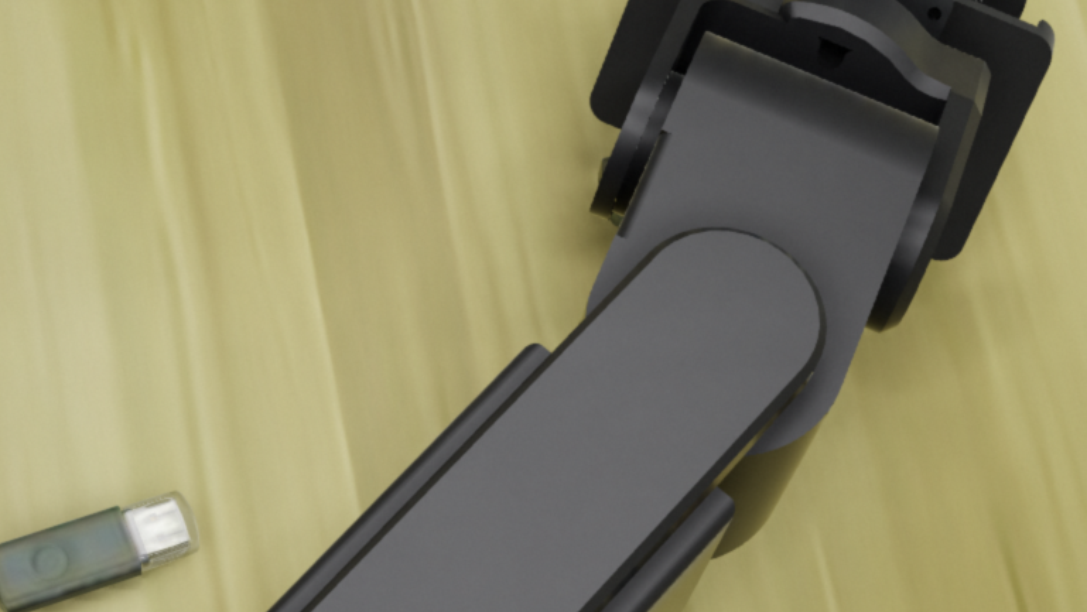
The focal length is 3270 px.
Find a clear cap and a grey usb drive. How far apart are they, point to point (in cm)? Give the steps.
Clear cap: at (157, 525), depth ≈ 82.6 cm
Grey usb drive: at (33, 560), depth ≈ 82.0 cm
Difference across the image ≈ 3.2 cm
Depth difference = 82.6 - 82.0 = 0.6 cm
Total distance = sqrt(difference across the image^2 + depth difference^2) = sqrt(3.2^2 + 0.6^2) = 3.3 cm
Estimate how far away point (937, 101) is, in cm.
76.0
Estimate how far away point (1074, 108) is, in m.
0.899
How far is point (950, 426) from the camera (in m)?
0.862
